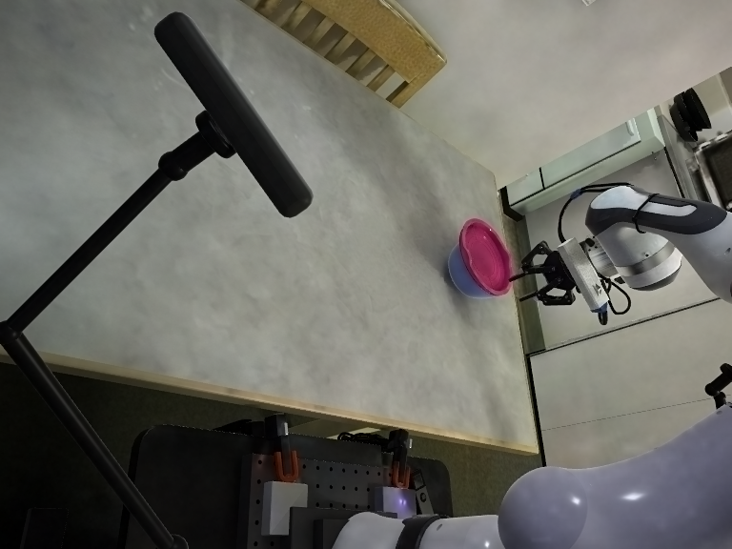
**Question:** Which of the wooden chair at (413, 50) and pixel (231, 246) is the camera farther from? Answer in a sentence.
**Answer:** That's the wooden chair at (413, 50).

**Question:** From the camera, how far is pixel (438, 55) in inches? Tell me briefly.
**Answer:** Roughly 51 inches from the viewpoint.

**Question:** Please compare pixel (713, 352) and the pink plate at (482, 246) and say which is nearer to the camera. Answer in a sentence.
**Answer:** That's the pink plate at (482, 246).

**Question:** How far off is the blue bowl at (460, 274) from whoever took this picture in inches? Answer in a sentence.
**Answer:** I'd say 47 inches.

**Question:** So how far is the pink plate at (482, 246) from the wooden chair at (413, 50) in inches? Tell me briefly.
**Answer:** Straight line: 18 inches.

